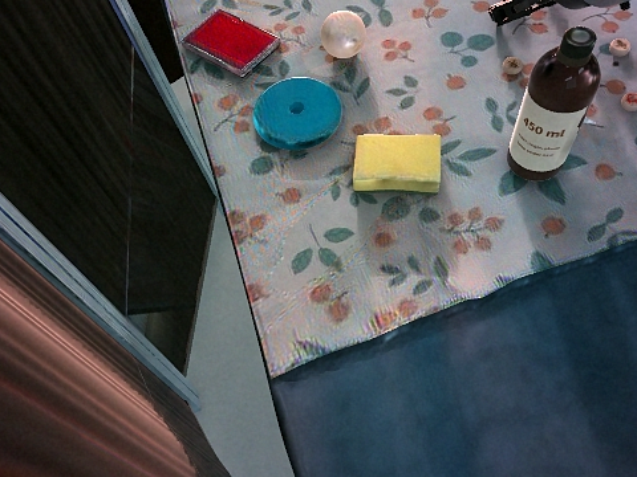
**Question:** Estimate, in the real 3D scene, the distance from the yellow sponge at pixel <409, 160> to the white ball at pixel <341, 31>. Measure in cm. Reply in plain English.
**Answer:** About 21.3 centimetres, straight-line.

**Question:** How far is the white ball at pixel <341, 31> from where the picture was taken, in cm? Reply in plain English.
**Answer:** Close to 75.0 centimetres.

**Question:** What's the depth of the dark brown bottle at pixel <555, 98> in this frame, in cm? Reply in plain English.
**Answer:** The depth is 55.1 centimetres.

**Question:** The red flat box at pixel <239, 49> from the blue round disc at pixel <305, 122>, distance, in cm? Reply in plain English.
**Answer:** It comes to 17.3 centimetres.

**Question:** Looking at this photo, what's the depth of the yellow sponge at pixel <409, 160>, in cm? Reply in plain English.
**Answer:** Somewhere near 67.0 centimetres.

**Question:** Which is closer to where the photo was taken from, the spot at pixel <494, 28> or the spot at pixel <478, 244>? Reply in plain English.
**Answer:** It looks like the spot at pixel <478, 244> is nearer.

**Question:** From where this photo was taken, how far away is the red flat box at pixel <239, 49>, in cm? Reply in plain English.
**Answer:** Its depth is about 81.0 centimetres.

